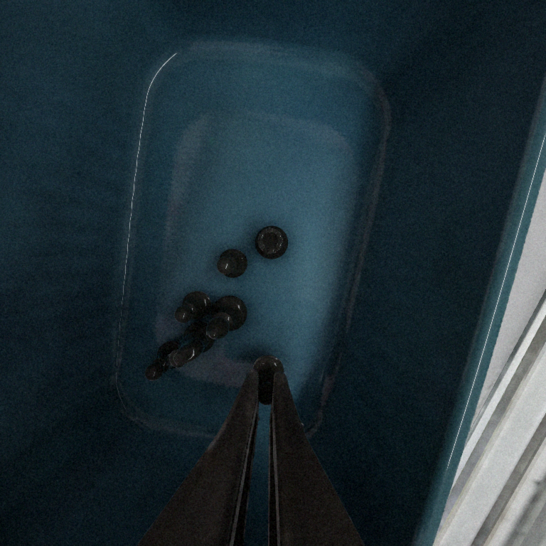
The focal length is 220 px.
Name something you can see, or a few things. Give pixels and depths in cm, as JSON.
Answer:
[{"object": "black pawn", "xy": [192, 308], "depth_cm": 10.9}]

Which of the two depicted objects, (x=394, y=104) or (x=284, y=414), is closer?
(x=284, y=414)

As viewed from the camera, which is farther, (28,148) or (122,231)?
(122,231)

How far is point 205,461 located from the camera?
52 mm

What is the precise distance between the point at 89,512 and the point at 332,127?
210 millimetres

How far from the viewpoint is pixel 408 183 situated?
9.6 centimetres

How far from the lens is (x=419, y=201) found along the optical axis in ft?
0.288

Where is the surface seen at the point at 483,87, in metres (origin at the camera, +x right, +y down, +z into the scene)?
(0.066, -0.059, 0.068)

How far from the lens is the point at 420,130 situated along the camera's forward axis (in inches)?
3.66

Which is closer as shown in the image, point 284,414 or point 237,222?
point 284,414

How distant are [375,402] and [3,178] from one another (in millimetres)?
162

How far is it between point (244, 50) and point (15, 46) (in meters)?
0.088

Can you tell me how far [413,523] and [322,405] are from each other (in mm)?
63

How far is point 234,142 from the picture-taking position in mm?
115

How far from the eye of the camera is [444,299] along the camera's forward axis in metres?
0.070

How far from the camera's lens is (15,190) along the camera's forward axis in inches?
2.95

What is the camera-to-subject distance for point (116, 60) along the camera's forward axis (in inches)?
3.79

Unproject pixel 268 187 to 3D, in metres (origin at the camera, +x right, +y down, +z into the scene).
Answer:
(-0.003, -0.047, 0.117)
